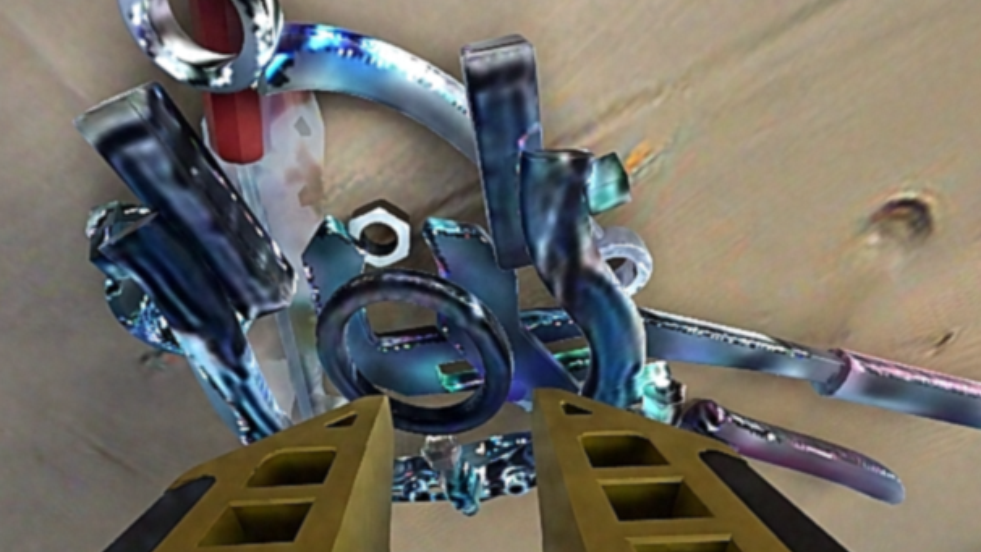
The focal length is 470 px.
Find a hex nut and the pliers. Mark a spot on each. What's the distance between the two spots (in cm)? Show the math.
Hex nut: at (381, 212), depth: about 10.7 cm
Pliers: at (968, 407), depth: about 13.1 cm
Offset in the image plane: about 16.8 cm
Depth offset = 13.1 - 10.7 = 2.4 cm
Straight-line distance = sqrt(offset in the image plane^2 + depth offset^2) = sqrt(16.8^2 + 2.4^2) = 17.0 cm
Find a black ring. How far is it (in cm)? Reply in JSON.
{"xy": [347, 377], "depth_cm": 11.4}
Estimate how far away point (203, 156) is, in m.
0.09
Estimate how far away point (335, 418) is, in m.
0.08
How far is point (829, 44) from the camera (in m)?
0.10
